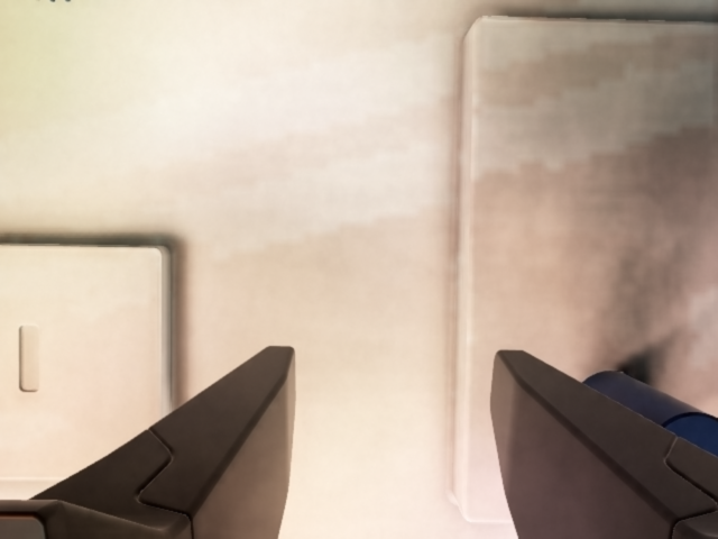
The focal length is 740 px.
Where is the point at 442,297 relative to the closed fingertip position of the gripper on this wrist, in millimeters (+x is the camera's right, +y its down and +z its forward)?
(14, -11, 55)

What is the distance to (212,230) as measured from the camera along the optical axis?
0.165 metres

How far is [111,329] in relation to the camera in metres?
0.157

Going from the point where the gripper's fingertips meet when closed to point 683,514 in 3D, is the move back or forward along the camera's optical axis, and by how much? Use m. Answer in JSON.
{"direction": "back", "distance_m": 0.051}

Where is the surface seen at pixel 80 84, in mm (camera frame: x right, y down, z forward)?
(-61, -40, 163)

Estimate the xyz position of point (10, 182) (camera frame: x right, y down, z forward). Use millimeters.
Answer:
(-77, -19, 163)

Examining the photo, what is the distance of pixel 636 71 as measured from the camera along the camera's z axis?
153 millimetres

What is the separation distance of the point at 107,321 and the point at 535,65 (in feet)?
0.341

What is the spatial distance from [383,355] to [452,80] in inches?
2.50

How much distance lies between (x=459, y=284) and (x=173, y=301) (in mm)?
64

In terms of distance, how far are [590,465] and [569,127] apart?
0.094m

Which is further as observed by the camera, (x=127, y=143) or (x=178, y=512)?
(x=127, y=143)

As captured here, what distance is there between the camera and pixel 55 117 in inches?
6.41

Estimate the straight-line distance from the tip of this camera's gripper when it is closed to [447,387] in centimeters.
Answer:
5.9

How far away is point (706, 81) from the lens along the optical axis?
15.4cm

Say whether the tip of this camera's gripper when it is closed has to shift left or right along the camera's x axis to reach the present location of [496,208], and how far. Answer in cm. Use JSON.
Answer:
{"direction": "right", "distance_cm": 2.3}

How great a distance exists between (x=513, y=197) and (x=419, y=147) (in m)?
0.025

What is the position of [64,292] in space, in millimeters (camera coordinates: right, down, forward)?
(-62, 5, 156)

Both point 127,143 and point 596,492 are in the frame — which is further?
point 127,143

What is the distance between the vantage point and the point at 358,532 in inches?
6.69

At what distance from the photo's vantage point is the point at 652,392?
0.447ft

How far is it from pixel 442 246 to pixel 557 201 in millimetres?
27

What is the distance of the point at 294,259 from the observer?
166mm

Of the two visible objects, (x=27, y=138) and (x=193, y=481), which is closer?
(x=193, y=481)

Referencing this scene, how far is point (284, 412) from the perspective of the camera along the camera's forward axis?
0.313 feet
